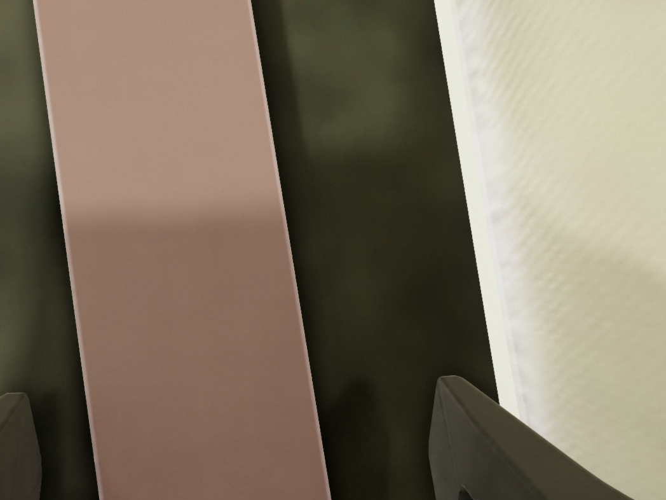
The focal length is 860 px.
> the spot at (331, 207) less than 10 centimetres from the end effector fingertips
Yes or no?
Yes.
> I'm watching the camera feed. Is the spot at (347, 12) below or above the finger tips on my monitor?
Above.
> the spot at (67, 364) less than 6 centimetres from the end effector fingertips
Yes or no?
Yes.
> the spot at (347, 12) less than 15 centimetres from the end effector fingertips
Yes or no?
Yes.
